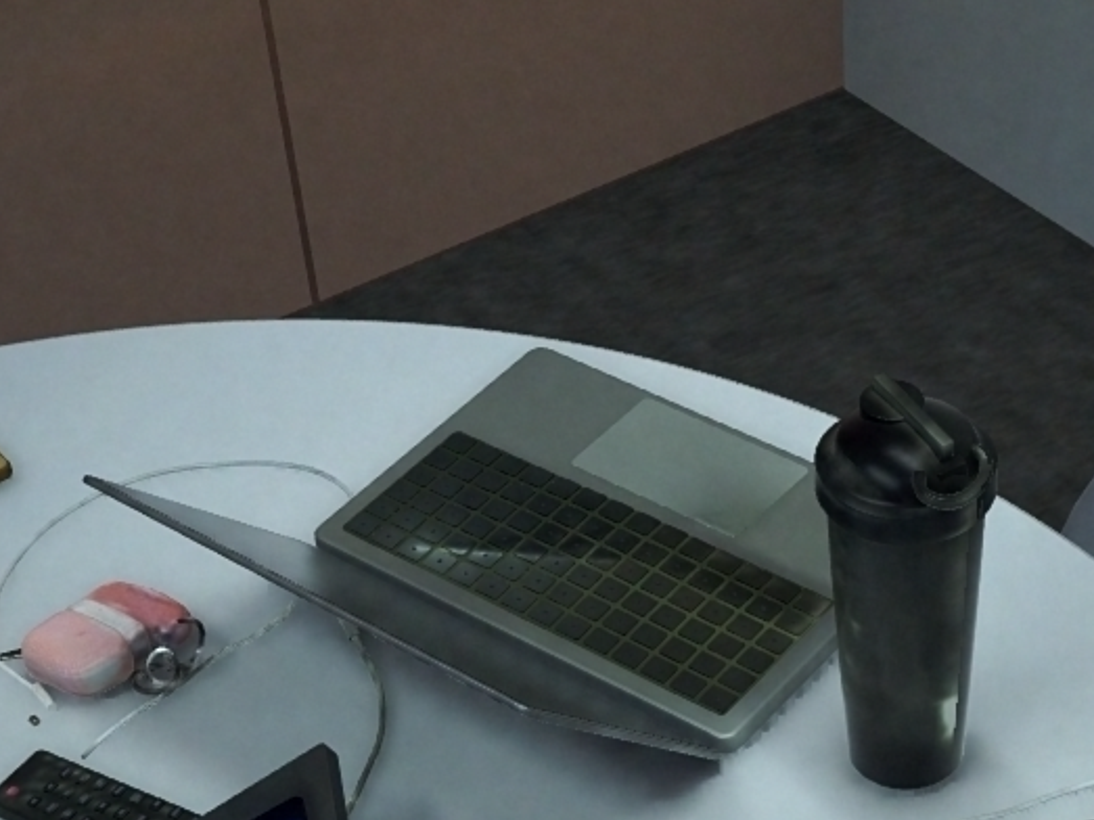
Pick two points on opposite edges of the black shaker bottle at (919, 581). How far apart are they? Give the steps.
Real size: about 7.6 cm
Edge pixels: (833, 581), (980, 581)
Apparent size = 980 - 833 = 147 px
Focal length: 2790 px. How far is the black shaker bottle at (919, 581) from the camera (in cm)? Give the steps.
Distance = focal length * real size / apparent size = 2790 * 7.6 / 147 = 144.2 cm
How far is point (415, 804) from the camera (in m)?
1.521
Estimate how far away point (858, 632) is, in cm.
143.7
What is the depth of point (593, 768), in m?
1.537
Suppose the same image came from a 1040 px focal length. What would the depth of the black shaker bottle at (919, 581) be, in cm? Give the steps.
Distance = focal length * real size / apparent size = 1040 * 7.6 / 147 = 53.8 cm
